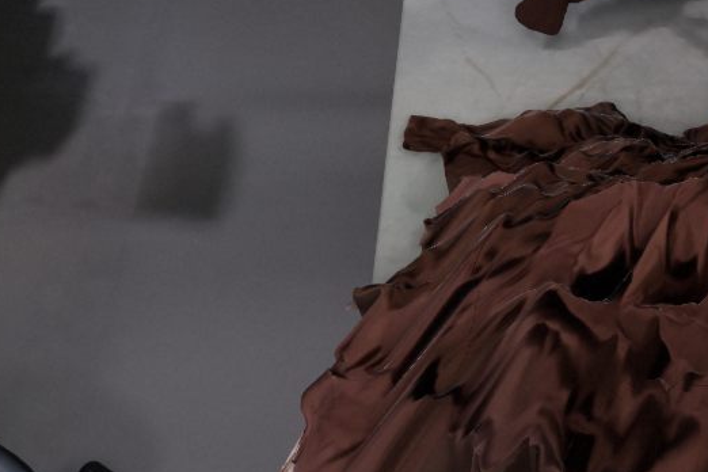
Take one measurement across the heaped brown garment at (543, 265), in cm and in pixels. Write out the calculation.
True size ≈ 22.0 cm
Edges: (461, 398), (590, 191)
Size in the image = √((590 − 461)² + (398 − 191)²) = 244 px
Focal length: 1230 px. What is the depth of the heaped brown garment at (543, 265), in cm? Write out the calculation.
Depth = focal length × true size / size in the image = 1230 × 22.0 / 244 = 110.9 cm
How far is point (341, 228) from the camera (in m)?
2.423
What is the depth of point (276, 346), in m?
2.283
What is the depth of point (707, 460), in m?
0.998
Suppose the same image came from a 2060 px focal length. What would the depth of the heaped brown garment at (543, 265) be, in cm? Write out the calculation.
Depth = focal length × true size / size in the image = 2060 × 22.0 / 244 = 185.7 cm
